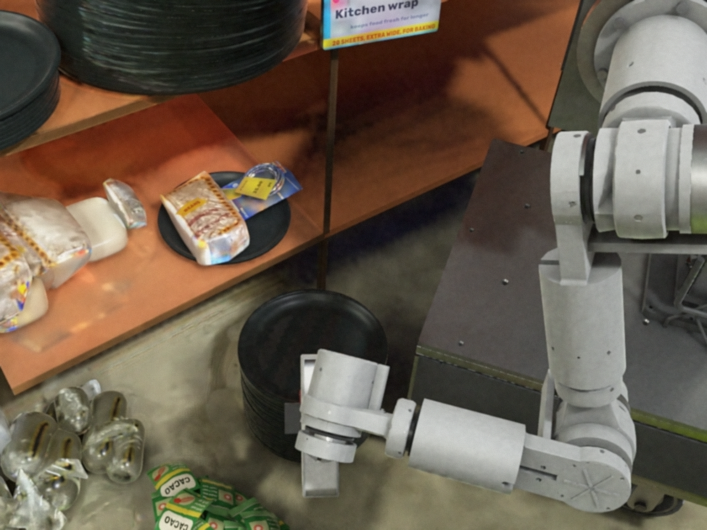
I need to know which is nearer the camera, pixel (452, 215) or the washing line coil near (269, 187).
washing line coil near (269, 187)

depth from camera for the bean bag near (24, 215)
(Unit: metres)
1.38

What's the camera's distance to pixel (673, 180)? (Unit: metres)
0.61

From where the camera stands, is pixel (418, 220) or pixel (121, 104) closer?
pixel (121, 104)

Need depth of pixel (603, 33) from the camera. (Unit: metres)
0.79

How far back from the lens is pixel (54, 189)? (Unit: metres)
1.62

Between the bean bag near (24, 215) and the washing line coil near (269, 187), what's the distance? (Unit: metres)
0.45

